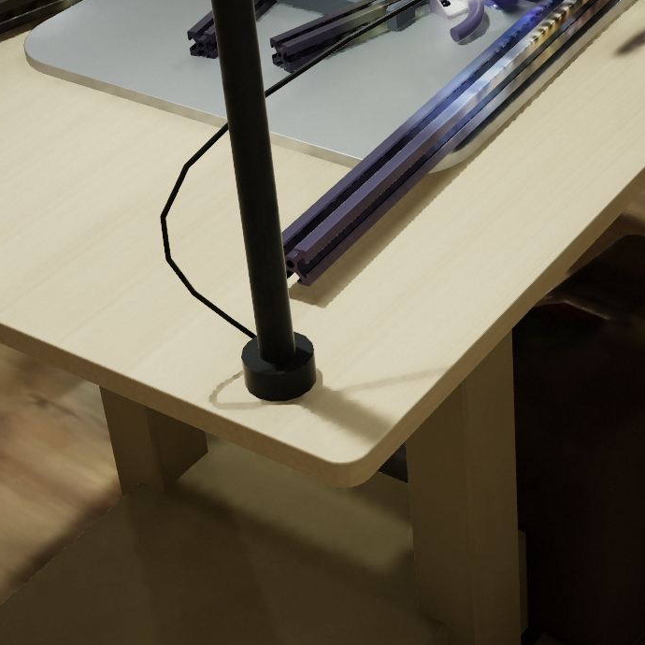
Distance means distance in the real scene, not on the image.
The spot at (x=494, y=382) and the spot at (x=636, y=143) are 0.26 m apart.
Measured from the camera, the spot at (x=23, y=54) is 1.54 m away.
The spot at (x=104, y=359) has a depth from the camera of 1.15 m.
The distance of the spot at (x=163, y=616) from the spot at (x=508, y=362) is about 0.45 m.
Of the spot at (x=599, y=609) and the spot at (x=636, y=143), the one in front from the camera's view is the spot at (x=636, y=143).
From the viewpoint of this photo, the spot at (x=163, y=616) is 1.67 m away.
